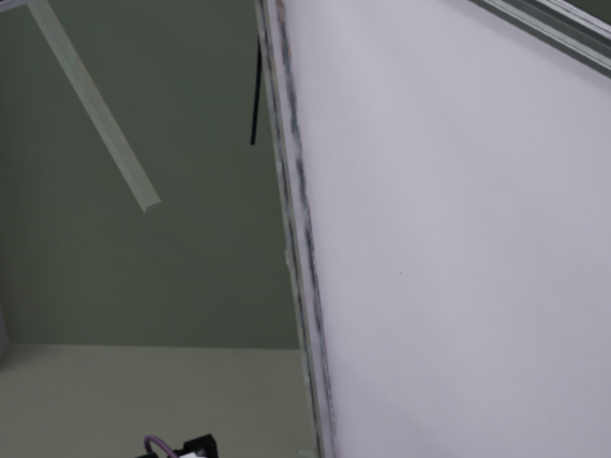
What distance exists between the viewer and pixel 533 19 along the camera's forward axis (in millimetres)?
1730

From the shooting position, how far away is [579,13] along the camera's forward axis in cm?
169.0

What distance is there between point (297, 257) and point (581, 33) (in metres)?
0.752

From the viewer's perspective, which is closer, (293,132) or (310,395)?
(293,132)

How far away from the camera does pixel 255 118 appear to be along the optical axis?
8.118 feet

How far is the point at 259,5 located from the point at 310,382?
0.522 meters

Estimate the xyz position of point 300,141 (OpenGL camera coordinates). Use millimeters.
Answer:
(-5, 100, -2268)

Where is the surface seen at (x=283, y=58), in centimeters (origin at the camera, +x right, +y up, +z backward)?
(-2.4, 19.0, -221.7)

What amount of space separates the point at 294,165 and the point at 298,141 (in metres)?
0.029

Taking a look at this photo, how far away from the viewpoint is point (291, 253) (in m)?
2.359

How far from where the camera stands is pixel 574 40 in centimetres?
169.0

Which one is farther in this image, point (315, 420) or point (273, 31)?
point (315, 420)

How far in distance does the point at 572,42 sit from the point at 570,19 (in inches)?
0.80

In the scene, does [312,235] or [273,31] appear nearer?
[273,31]

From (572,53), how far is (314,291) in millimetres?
770

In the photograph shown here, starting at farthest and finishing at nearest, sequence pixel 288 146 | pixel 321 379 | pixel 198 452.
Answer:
pixel 321 379 → pixel 288 146 → pixel 198 452

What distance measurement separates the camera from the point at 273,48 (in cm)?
219.3

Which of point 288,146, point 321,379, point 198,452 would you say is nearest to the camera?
point 198,452

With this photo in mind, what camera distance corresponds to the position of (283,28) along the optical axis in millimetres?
2197

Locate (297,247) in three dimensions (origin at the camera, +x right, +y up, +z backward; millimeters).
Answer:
(-9, -21, -2336)

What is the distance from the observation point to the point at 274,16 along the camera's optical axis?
217.5 cm

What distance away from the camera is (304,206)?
2.323 metres

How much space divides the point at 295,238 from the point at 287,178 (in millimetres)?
83
